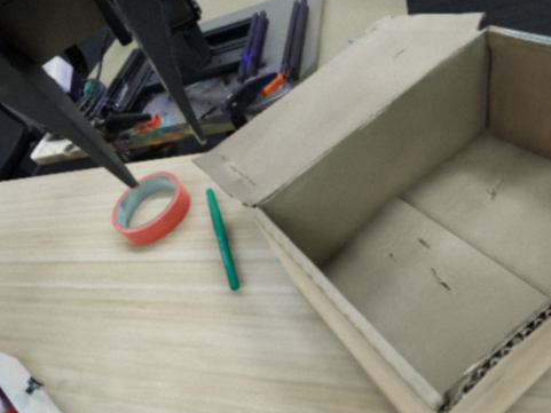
Input: Is the white box seen at (7, 367) or is pixel (506, 349) the farther one from the camera?
Output: white box seen at (7, 367)
Input: Can you tell me which is farther away, pixel (186, 193) or pixel (518, 152)?
Output: pixel (186, 193)
Input: Guess how far pixel (398, 311) is from the lens. In cm, please. Leave out the unit.
Output: 28.5
Input: Is pixel (332, 111) nearer than 20 cm to the camera or not? Reply YES or NO.
Output: NO
Input: Give the depth of pixel (472, 42) relative to the camera. In cm, please. Leave out the unit.
Output: 29.0
Input: Tell me how far into the scene pixel (52, 243) sits, measured from the camera. In cm, please. Leave out the unit.
Output: 50.6
